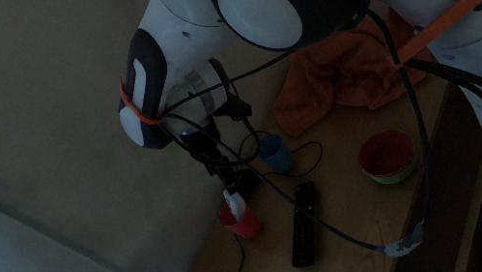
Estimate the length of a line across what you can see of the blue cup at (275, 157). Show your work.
Actual span ≈ 10.4 cm
Opposite edges: (263, 136), (284, 172)
Span in pixels = √((284 − 263)² + (172 − 136)²) = 42 px
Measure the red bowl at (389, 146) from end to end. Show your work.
Actual span ≈ 11.8 cm
Opposite edges: (361, 166), (412, 141)
Span in pixels = √((412 − 361)² + (166 − 141)²) = 57 px
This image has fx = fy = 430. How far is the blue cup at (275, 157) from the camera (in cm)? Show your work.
Depth = focal length × actual span ÷ span in pixels = 430 × 10.4 ÷ 42 = 106.5 cm
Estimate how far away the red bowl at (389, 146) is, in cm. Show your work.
Depth = focal length × actual span ÷ span in pixels = 430 × 11.8 ÷ 57 = 89.0 cm
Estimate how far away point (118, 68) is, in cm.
89.7
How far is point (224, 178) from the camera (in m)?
0.842
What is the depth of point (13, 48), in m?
0.737
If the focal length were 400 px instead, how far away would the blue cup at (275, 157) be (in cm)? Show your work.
Depth = focal length × actual span ÷ span in pixels = 400 × 10.4 ÷ 42 = 99.0 cm
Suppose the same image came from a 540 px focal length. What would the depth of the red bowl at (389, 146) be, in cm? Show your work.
Depth = focal length × actual span ÷ span in pixels = 540 × 11.8 ÷ 57 = 111.8 cm
